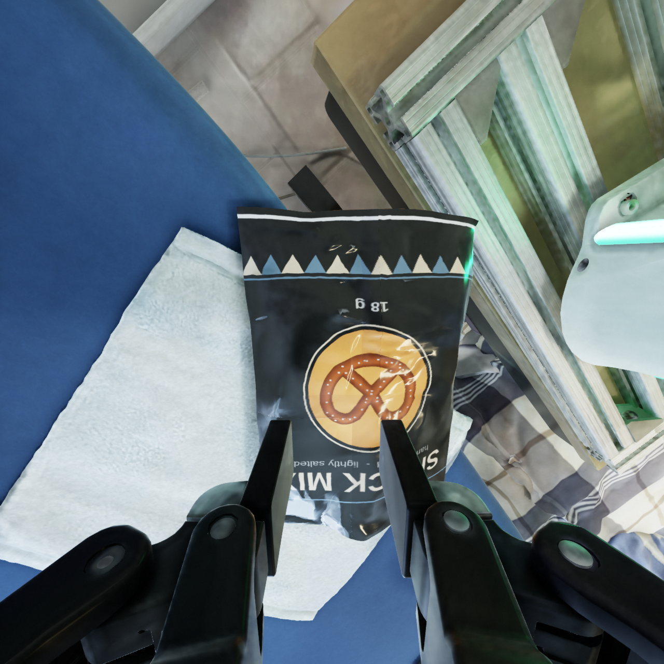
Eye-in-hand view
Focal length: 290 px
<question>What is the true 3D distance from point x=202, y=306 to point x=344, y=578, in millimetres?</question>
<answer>about 242 millimetres</answer>
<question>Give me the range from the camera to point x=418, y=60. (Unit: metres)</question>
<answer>about 0.184 metres</answer>
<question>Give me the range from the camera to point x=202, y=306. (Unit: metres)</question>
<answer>about 0.147 metres</answer>
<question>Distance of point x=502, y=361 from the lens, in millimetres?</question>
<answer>about 424 millimetres</answer>
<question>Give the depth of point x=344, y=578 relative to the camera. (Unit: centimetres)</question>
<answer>about 23.4 centimetres</answer>
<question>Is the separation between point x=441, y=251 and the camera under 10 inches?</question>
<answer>yes</answer>
